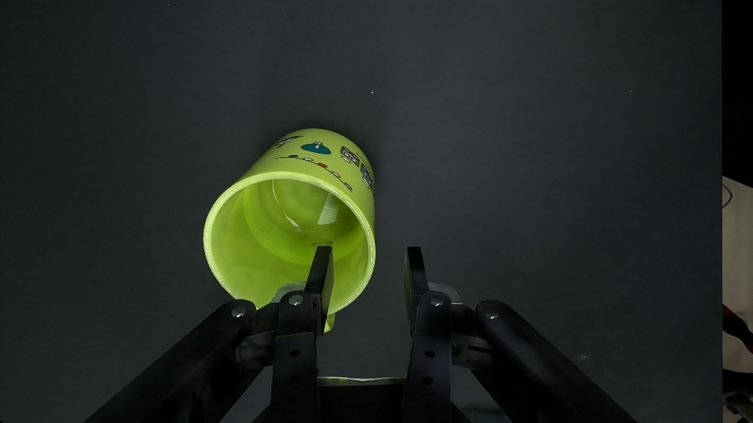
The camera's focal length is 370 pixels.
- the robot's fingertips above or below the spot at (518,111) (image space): Below.
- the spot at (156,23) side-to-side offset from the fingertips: 13.1 centimeters left.
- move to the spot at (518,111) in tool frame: 9.9 centimeters right / 5.3 centimeters up / 10.5 centimeters forward.
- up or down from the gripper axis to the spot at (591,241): Down.
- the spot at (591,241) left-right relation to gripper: Right.
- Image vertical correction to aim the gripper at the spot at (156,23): Up.
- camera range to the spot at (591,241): 29.0 centimeters.
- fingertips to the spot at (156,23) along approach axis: 10.5 centimeters.
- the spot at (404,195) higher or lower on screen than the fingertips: Higher.
